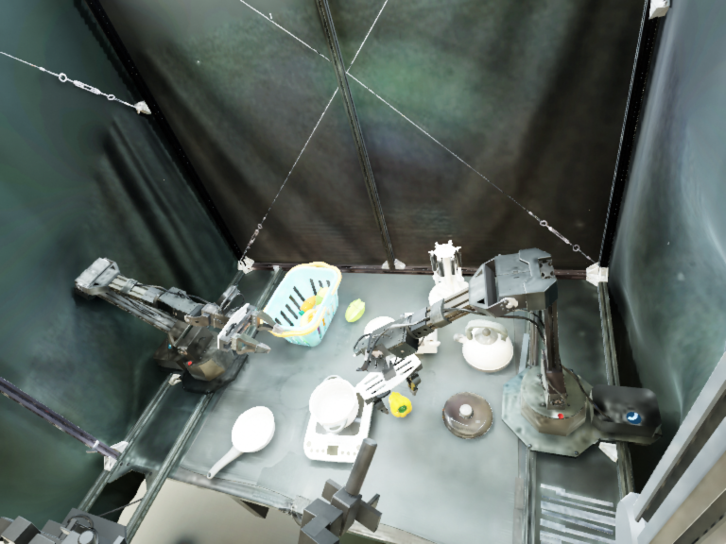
The distance from the camera to the teal basket located at 283,295 comes out to 49.8in.
The distance from the camera to the pot lid located at 477,416 comes out to 37.1in.
The distance from the camera to the white frying pan located at 257,422 comes out to 42.6in.
The distance from the camera to the white pot located at 325,404 comes out to 40.7in.
The distance from the camera to point 417,382 comes out to 36.6in.
The distance from the camera to point 128,422 comes out to 45.2in.
Point 285,433 sits 41.3in from the camera.
